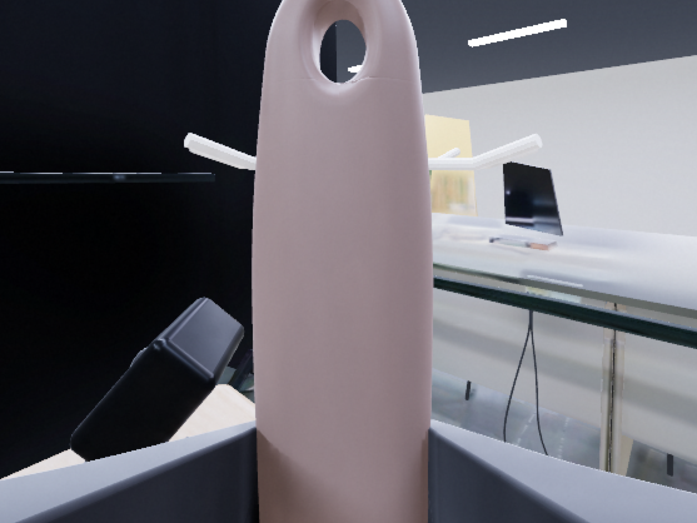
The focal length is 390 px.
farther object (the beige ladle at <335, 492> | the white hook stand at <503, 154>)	The white hook stand.
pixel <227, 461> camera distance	0.04 m.
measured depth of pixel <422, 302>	0.05 m.
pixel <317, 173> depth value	0.05 m.
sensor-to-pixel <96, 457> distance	0.13 m.
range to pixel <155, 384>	0.12 m.
